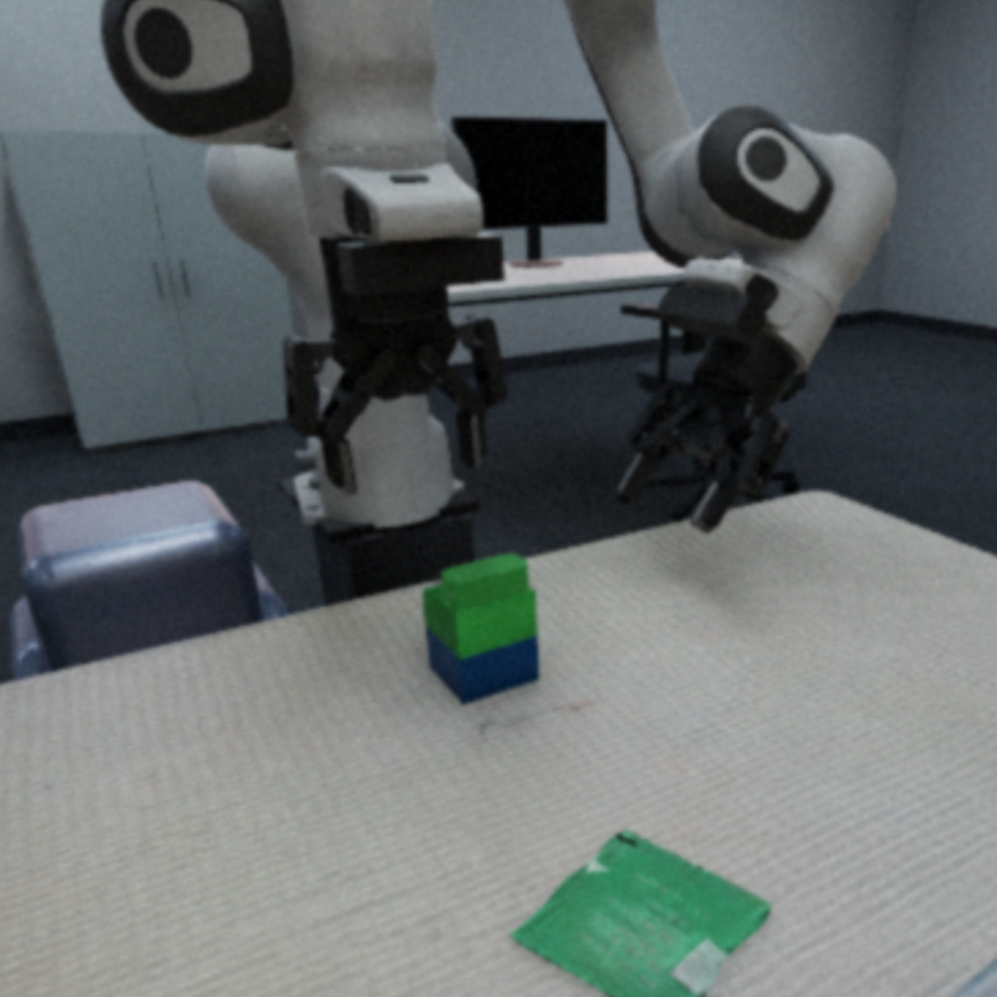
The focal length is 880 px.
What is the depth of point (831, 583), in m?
0.813
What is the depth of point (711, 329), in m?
0.681
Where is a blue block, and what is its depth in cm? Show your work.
Pixel: (473, 681)
Opposite edges: (428, 665), (537, 673)
Span in the image = √((537 − 428)² + (673 − 665)²) = 109 px
True span ≈ 8.4 cm
Distance = focal length × true span ÷ span in the image = 880 × 8.4 ÷ 109 = 67.8 cm
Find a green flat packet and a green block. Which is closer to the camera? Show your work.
Green flat packet: at (662, 921), depth ≈ 44.4 cm
Green block: at (487, 602), depth ≈ 61.5 cm
Comparison: 44.4 < 61.5
Answer: green flat packet
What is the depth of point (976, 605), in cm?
77.0
